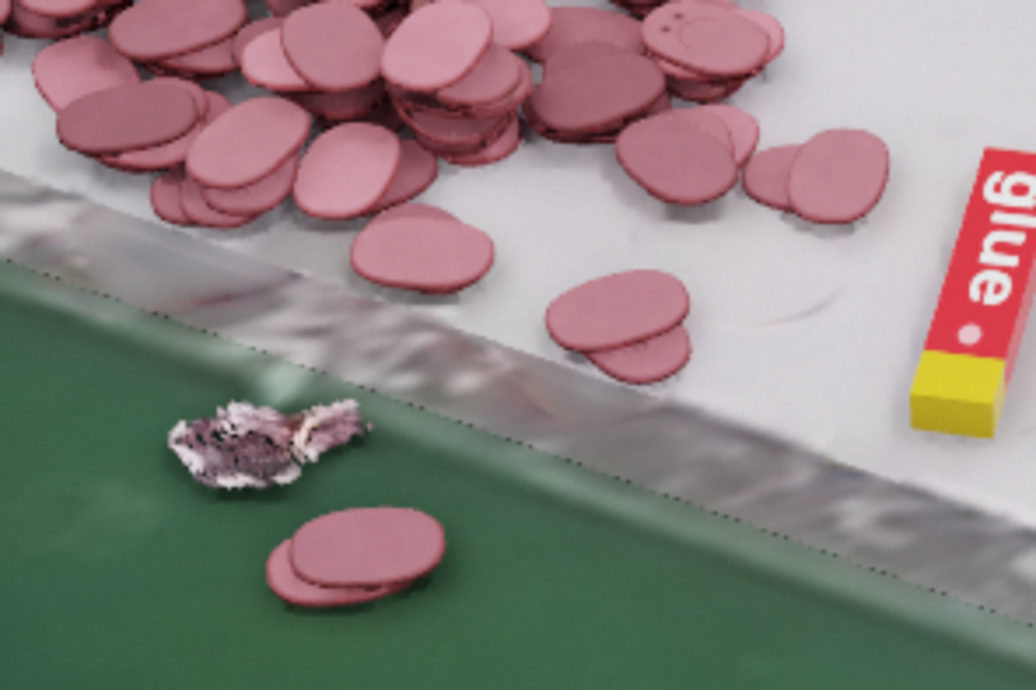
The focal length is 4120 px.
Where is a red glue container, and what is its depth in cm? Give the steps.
Location: (1006, 183)
Endpoints: (945, 279), (1031, 304)
Size in the image = √((1031 − 945)² + (304 − 279)²) = 90 px
Actual size ≈ 2.2 cm
Depth = focal length × actual size ÷ size in the image = 4120 × 2.2 ÷ 90 = 100.7 cm
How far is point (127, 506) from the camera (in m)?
0.949
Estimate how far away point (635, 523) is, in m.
0.945
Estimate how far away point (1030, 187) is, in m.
1.003
